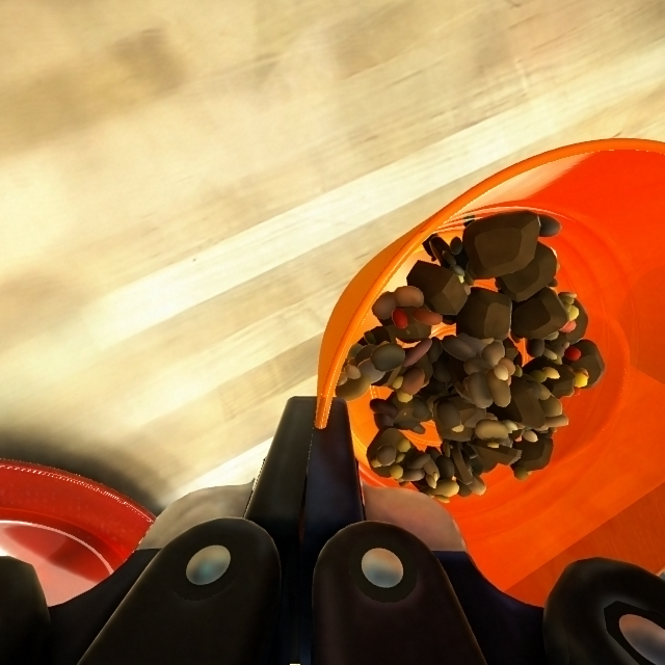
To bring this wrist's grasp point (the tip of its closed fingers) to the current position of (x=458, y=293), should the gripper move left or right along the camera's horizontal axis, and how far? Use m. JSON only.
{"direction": "right", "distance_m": 0.038}

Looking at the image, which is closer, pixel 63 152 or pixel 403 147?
pixel 63 152

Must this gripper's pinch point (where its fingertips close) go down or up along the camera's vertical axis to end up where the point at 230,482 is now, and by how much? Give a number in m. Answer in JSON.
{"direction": "down", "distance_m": 0.082}

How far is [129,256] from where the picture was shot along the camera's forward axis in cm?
19.1

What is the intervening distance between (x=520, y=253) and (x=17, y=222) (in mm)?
230

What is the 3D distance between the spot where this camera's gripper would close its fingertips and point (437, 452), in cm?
5.4

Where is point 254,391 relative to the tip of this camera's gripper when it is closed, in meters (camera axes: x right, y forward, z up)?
(-0.049, 0.152, -0.016)

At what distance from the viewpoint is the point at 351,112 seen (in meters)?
0.204

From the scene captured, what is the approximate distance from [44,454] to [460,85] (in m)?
0.343

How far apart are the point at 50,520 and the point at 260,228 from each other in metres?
0.219

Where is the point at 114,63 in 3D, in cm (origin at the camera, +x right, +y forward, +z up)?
(-10.9, 17.0, 13.4)

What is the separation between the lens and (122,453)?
0.706ft

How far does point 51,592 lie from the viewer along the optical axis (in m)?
0.217

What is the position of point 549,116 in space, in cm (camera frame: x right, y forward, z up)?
(15.2, 23.8, 15.1)

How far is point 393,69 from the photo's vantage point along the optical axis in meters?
0.204

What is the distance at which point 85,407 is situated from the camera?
204mm

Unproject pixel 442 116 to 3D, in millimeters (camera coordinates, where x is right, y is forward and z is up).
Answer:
(70, 219, 139)

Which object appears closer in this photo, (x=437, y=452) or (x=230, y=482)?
(x=437, y=452)

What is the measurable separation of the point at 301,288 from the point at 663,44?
0.319m

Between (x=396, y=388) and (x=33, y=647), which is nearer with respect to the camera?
(x=33, y=647)

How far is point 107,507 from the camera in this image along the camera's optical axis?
197 millimetres

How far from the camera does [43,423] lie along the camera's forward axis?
19.9 centimetres

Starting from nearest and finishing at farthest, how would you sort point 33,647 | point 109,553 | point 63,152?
1. point 33,647
2. point 63,152
3. point 109,553

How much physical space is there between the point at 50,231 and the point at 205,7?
0.140 meters

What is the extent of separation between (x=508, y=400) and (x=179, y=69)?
0.717ft

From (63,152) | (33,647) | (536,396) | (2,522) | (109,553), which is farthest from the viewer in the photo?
(109,553)

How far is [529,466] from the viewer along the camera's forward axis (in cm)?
11.9
